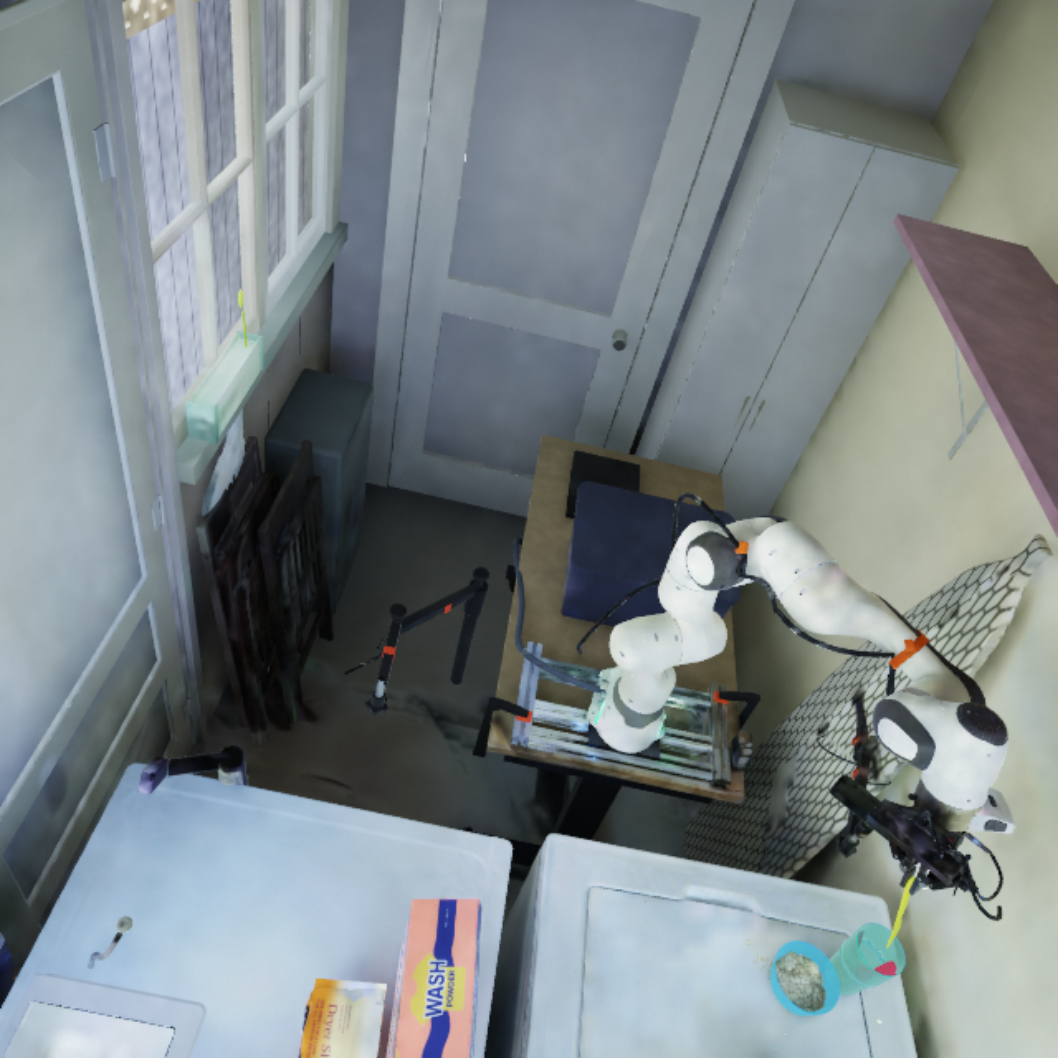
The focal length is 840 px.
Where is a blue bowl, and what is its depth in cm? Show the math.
Pixel: (795, 948)
Endpoints: (805, 942), (805, 1016)
Size in the image = 1016 − 942 = 74 px
True size ≈ 12.3 cm
Distance from the camera = focal length × true size / size in the image = 840 × 12.3 / 74 = 139.6 cm
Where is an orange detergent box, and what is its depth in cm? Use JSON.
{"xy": [433, 1019], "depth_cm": 113.6}
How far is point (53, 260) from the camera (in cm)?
126.9
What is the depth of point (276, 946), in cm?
137.8
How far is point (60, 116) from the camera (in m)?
1.204
